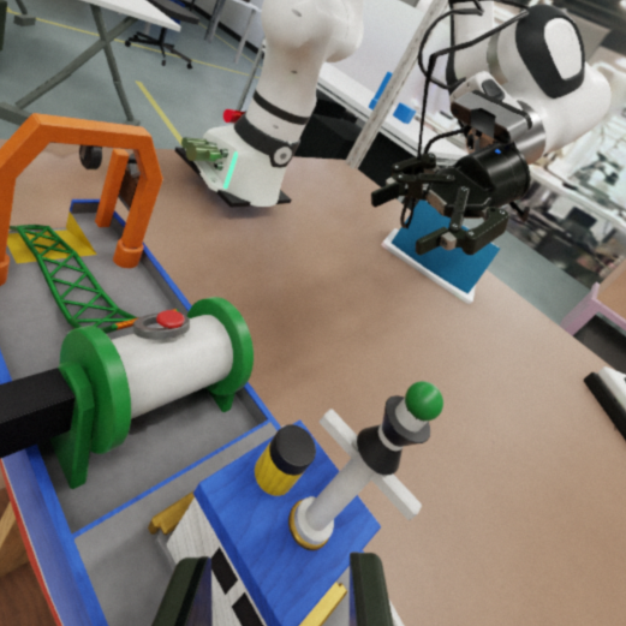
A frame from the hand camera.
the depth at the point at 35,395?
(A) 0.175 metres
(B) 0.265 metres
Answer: A
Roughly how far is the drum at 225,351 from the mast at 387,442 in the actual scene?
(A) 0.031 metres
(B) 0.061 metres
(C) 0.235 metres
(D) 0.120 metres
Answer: D
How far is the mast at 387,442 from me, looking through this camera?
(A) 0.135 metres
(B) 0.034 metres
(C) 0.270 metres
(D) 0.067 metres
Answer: A
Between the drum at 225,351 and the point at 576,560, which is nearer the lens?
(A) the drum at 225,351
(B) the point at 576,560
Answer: A
